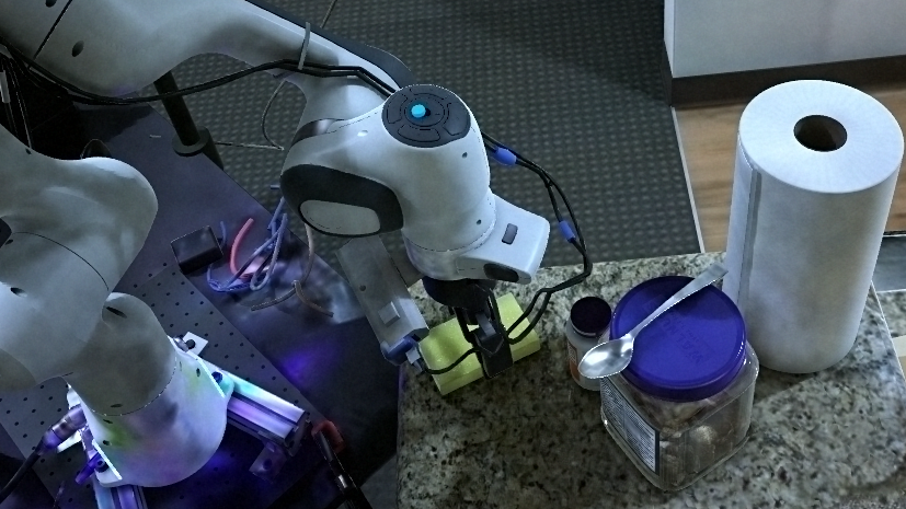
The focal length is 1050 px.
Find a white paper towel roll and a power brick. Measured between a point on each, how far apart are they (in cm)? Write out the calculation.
White paper towel roll: at (813, 223), depth ~ 87.1 cm
Power brick: at (204, 250), depth ~ 150.6 cm
Gap across the image ~ 67.2 cm
Depth gap = 150.6 - 87.1 = 63.5 cm
Straight-line distance = sqrt(gap across the image**2 + depth gap**2) = sqrt(67.2**2 + 63.5**2) = 92.5 cm
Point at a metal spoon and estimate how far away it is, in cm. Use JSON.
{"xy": [617, 354], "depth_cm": 88.4}
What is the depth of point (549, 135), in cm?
263.8
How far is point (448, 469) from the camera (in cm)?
102.1
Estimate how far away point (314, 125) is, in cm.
89.8
